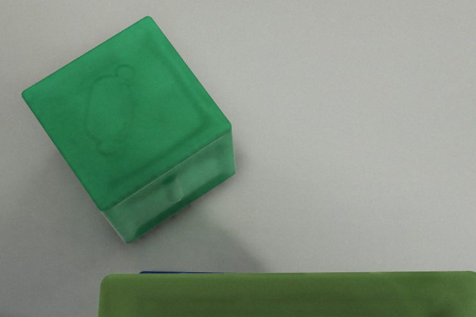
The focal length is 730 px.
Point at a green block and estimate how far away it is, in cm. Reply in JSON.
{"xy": [168, 156], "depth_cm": 24.9}
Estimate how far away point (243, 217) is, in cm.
29.8
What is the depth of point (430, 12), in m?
0.325
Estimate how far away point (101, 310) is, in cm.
10.0
